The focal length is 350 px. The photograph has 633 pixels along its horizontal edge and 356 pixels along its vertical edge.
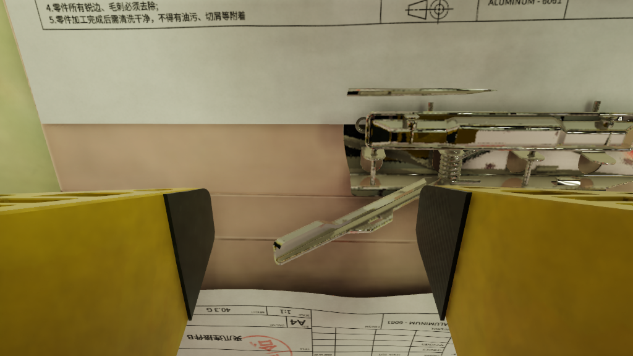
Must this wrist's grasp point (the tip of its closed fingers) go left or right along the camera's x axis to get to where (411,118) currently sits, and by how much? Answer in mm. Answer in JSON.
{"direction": "right", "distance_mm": 24}

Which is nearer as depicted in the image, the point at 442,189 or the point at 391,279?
the point at 442,189

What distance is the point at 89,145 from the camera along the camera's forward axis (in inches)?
4.80

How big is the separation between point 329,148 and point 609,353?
0.09 metres

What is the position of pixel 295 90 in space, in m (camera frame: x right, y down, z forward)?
(-0.007, -0.028, 0.110)

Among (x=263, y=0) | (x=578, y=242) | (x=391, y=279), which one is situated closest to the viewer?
(x=578, y=242)

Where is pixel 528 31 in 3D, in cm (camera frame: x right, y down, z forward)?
(6.0, -4.1, 9.9)

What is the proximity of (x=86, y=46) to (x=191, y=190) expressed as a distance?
0.07 metres

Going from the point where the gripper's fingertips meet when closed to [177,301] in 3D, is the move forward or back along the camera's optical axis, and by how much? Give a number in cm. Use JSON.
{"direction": "back", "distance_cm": 2.0}

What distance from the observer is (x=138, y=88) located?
112 mm

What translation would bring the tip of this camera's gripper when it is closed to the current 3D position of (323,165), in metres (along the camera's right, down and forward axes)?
(0.003, -0.012, 0.034)

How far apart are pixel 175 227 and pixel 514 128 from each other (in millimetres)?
81

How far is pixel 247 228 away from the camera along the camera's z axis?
130 mm

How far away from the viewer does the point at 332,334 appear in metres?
0.14

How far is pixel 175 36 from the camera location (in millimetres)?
106

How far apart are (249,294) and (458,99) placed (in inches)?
3.82

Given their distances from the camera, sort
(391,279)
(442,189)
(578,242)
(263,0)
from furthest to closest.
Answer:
(391,279), (263,0), (442,189), (578,242)

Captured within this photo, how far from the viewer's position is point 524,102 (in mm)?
106

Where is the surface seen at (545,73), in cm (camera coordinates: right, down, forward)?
(6.7, -3.1, 10.2)

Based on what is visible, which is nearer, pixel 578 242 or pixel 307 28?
pixel 578 242

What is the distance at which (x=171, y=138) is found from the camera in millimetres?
119

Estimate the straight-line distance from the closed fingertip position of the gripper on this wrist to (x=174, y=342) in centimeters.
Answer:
4.1

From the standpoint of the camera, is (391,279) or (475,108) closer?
(475,108)

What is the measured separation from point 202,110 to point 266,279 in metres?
0.07

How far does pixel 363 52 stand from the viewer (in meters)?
0.10

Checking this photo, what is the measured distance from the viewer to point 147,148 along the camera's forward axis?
0.12m

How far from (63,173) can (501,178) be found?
0.15 meters
